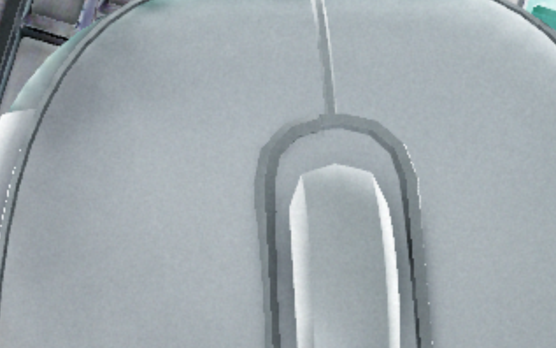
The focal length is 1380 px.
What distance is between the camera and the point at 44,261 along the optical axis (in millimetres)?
89

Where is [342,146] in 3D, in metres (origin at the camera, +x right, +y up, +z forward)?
(0.004, 0.002, 0.091)

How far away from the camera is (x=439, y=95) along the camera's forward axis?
0.093 meters

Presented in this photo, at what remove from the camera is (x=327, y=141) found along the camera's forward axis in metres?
0.091

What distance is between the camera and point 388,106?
0.304 ft

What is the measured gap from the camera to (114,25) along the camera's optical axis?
0.099 metres

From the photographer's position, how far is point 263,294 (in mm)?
87

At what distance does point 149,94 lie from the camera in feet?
0.306

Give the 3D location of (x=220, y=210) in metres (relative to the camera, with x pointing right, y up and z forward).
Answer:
(-0.004, -0.002, 0.089)

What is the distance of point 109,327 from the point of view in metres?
0.086

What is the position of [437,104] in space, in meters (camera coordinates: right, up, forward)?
(0.011, 0.005, 0.093)

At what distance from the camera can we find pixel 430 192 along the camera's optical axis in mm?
90
